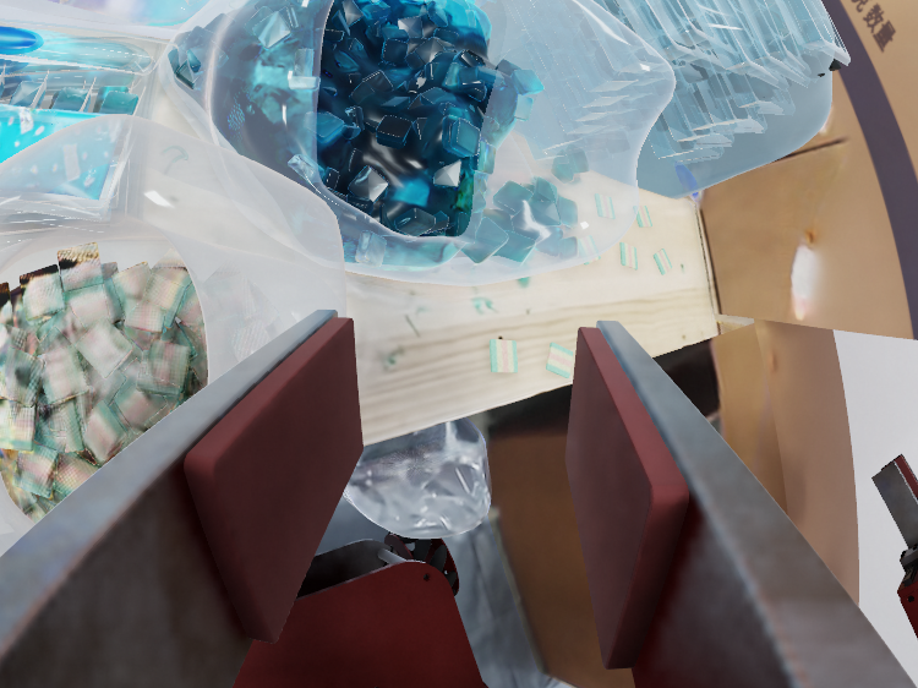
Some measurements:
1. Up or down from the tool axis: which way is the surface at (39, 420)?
Down
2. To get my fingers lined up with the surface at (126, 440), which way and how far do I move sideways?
Left: 162 mm
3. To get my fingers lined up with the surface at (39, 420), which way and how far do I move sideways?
Left: 198 mm
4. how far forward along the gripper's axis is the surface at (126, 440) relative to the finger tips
77 mm
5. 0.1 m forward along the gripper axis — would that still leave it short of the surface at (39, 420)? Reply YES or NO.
NO
